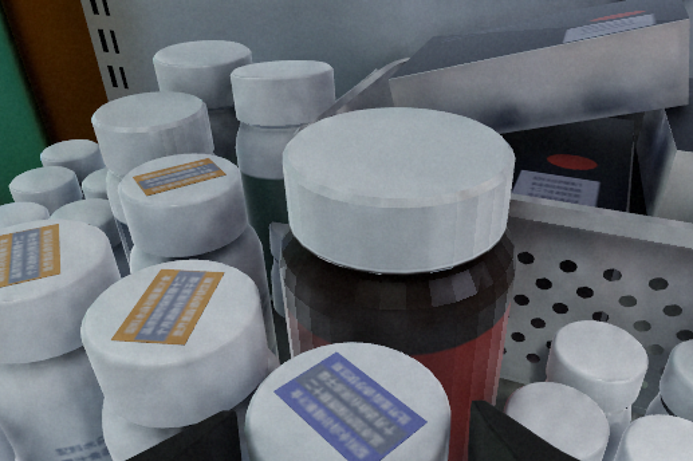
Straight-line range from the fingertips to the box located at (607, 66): 16.3 centimeters.
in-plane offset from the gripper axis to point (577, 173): Right by 7.9 centimeters / up by 2.6 centimeters.
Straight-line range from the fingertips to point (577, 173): 15.1 centimeters.
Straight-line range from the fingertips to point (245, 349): 3.2 centimeters.
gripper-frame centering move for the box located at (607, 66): Right by 8.4 centimeters / up by 6.5 centimeters.
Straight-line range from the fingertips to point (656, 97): 16.7 centimeters.
